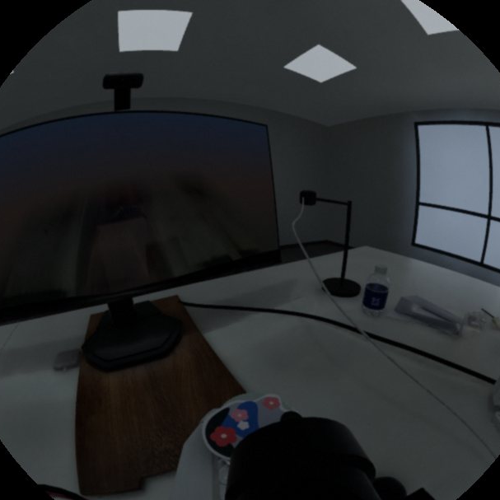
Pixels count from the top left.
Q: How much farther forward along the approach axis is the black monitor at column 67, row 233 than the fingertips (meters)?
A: 0.180 m along the approach axis.
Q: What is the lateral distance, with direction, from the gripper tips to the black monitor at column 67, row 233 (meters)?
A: Maybe 0.292 m left.
